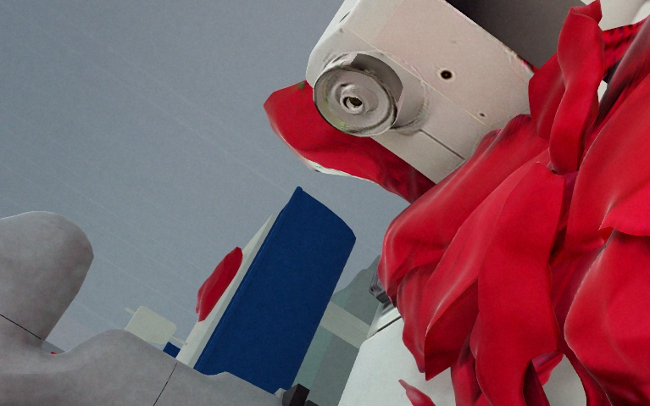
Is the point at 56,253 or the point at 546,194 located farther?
the point at 56,253

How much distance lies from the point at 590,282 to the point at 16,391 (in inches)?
23.77

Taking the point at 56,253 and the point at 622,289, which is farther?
the point at 56,253

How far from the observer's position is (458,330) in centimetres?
43.4

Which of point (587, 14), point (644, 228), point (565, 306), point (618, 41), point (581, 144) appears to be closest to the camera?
point (644, 228)

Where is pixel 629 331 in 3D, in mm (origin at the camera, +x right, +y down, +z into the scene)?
(116, 49, 255)

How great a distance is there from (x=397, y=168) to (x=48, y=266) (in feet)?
1.29

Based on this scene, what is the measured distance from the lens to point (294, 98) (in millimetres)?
707

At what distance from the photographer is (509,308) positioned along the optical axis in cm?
34.4

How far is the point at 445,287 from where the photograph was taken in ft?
1.44

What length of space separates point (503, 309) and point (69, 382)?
516mm

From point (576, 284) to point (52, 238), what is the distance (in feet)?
1.88

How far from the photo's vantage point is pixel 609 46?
0.53 m

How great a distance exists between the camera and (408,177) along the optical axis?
0.72m

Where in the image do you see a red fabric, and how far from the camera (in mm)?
(525, 313), 333 mm

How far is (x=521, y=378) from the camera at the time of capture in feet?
1.08

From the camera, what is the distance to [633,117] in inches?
12.01

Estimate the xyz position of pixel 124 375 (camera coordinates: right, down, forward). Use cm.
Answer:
(-21.4, 18.3, 71.1)
